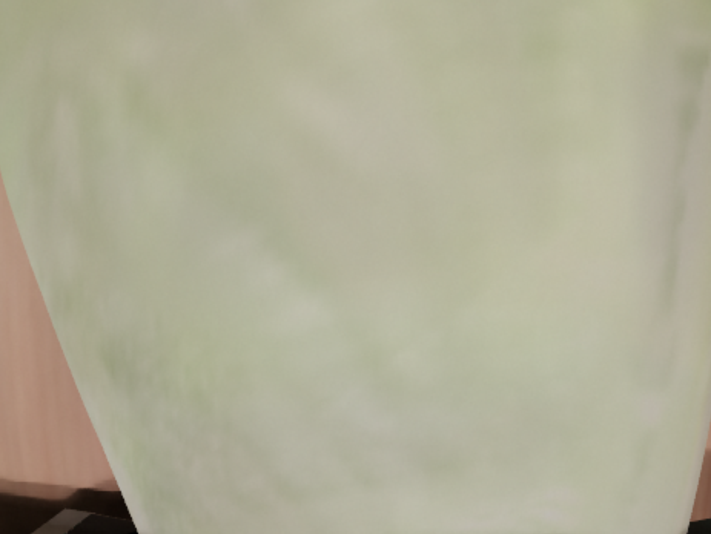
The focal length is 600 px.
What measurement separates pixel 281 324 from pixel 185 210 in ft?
0.034

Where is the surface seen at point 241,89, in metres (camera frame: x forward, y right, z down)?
(0.038, -0.008, -0.012)

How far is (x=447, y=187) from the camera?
3.8 centimetres

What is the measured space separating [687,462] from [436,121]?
1.68 inches

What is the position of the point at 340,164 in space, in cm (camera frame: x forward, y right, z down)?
(3.8, -0.1, -0.7)

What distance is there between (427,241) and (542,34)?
0.016 m

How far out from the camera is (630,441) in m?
0.045

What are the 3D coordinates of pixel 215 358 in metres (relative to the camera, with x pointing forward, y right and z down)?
(0.044, -0.010, 0.007)

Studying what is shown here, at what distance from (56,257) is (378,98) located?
3.0 centimetres

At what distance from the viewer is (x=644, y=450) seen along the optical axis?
0.151ft

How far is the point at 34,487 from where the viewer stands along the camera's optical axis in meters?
0.100

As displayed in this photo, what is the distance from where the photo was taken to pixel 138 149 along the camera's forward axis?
4.1cm

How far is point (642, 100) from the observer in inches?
1.53

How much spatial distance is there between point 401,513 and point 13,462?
9.2 centimetres

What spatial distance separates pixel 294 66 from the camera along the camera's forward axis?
0.122ft

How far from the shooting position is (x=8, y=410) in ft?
0.326

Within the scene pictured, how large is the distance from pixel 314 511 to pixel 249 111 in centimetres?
3.0

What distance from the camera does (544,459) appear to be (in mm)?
43
